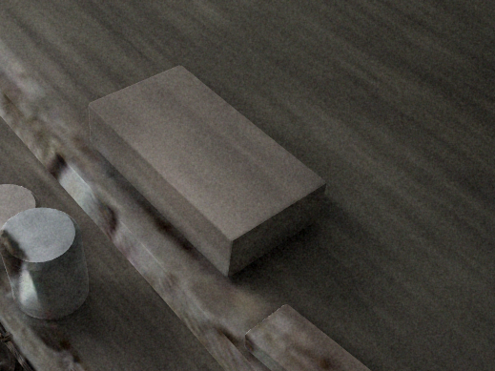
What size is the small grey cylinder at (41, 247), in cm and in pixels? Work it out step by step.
Real size ≈ 12.3 cm
Edges: (31, 209), (61, 317)
Size in pixels = √((61 - 31)² + (317 - 209)²) = 112 px
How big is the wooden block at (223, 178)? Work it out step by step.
Real size ≈ 13.2 cm
Edges: (128, 85), (286, 240)
Size in pixels = √((286 - 128)² + (240 - 85)²) = 221 px
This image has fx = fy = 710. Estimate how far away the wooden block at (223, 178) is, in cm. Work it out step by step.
Depth = focal length · real size / size in pixels = 710 · 13.2 / 221 = 42.4 cm
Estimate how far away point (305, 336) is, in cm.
33.8
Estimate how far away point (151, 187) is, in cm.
39.0
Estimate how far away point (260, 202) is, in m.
0.367
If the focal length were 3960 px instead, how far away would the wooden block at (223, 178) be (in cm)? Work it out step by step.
Depth = focal length · real size / size in pixels = 3960 · 13.2 / 221 = 236.5 cm
